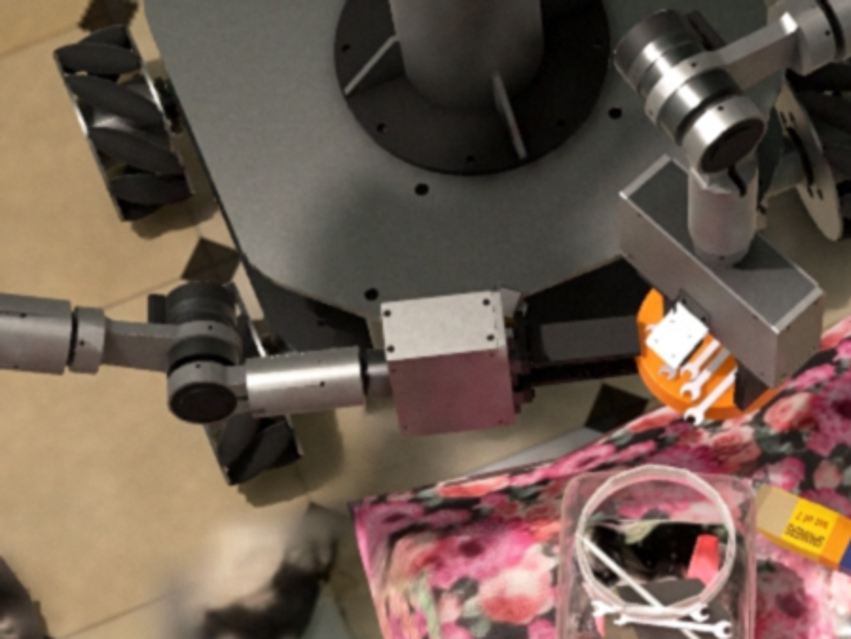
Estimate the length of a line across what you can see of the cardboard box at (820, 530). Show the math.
True span ~ 4.0 cm
Endpoints: (808, 559), (829, 510)
Apparent span = sqrt((829 - 808)**2 + (559 - 510)**2) = 53 px
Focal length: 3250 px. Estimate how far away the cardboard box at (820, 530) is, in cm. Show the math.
Distance from the camera = focal length * true span / apparent span = 3250 * 4.0 / 53 = 245.3 cm
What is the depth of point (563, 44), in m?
2.929
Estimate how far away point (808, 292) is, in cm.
204.4
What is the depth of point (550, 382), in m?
2.294
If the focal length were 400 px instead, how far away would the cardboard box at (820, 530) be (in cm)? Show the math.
Distance from the camera = focal length * true span / apparent span = 400 * 4.0 / 53 = 30.2 cm
